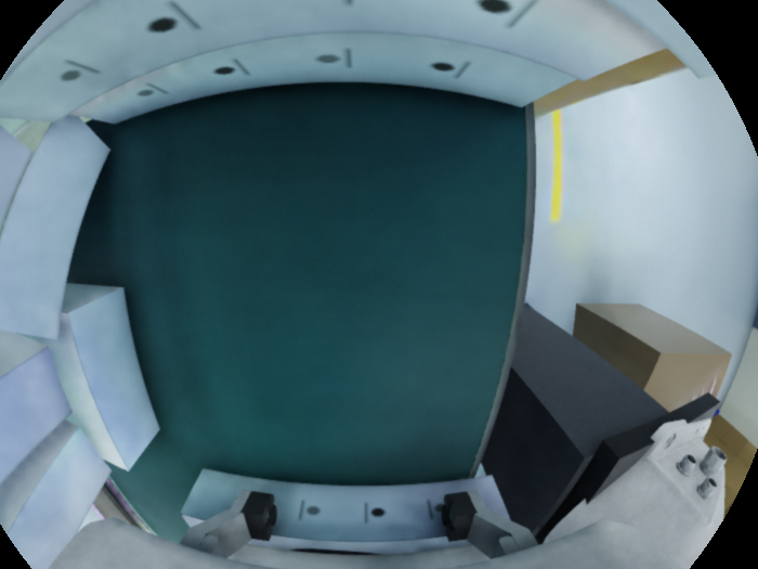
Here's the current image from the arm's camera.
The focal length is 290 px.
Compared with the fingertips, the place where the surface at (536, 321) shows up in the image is higher.
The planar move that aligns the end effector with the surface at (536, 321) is 26.3 centimetres right and 4.0 centimetres up.
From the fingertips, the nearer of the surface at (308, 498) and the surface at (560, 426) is the surface at (308, 498).
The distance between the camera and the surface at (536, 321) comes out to 38.0 centimetres.
